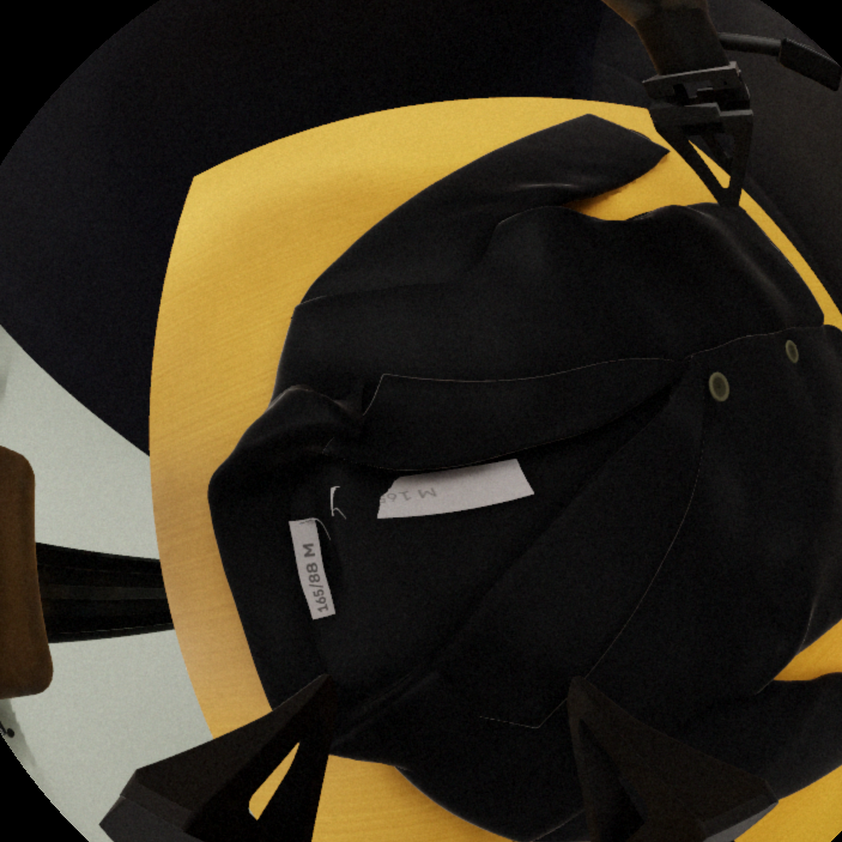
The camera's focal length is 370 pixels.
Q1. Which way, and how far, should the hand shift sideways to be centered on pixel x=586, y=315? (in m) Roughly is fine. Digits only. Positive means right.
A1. +0.09

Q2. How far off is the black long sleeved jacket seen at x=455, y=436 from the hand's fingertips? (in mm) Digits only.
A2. 130

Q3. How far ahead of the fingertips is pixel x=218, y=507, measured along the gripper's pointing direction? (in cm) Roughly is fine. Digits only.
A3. 9

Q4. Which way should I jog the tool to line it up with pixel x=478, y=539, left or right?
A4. right

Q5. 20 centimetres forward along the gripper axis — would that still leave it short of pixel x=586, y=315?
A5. No

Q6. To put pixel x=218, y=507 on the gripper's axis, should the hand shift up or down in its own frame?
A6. up

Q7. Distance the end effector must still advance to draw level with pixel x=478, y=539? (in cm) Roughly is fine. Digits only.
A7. 11

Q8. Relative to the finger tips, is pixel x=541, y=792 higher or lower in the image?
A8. Lower

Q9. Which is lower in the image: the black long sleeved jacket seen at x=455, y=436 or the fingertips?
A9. The fingertips

